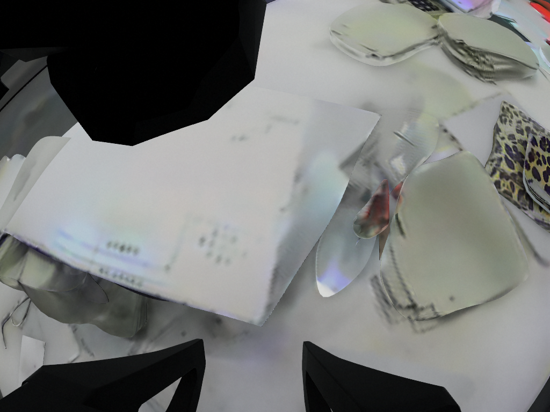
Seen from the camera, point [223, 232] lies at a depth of 164 mm.
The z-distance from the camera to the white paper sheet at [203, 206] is 170 mm.
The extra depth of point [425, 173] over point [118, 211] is 93 mm.
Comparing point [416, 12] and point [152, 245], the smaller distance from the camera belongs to point [152, 245].
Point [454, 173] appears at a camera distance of 243 mm.
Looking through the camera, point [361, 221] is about 245 mm away.
